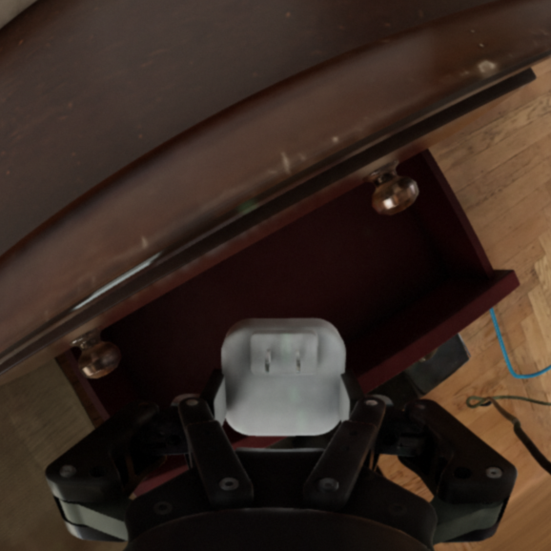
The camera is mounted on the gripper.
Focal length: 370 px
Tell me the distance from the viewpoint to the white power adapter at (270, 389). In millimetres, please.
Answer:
Its depth is about 175 mm.
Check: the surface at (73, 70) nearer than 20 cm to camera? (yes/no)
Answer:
Yes
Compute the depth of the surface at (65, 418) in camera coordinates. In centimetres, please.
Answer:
Estimated at 64.1 cm.
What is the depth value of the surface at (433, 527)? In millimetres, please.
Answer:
It's 74 mm away.
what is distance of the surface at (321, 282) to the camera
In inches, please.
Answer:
Around 13.9 in.
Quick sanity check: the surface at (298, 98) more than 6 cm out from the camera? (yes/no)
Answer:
Yes
